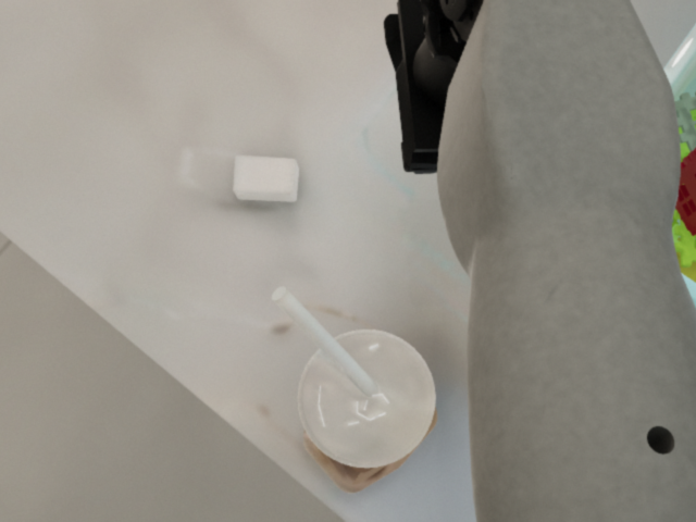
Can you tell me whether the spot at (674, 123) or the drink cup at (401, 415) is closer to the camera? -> spot at (674, 123)
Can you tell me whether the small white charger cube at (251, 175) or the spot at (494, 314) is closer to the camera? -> spot at (494, 314)
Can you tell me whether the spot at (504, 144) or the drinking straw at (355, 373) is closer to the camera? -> spot at (504, 144)
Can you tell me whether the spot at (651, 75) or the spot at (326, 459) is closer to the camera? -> spot at (651, 75)
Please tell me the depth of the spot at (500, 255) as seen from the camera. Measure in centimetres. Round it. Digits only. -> 42
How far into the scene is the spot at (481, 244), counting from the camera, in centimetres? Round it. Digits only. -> 44
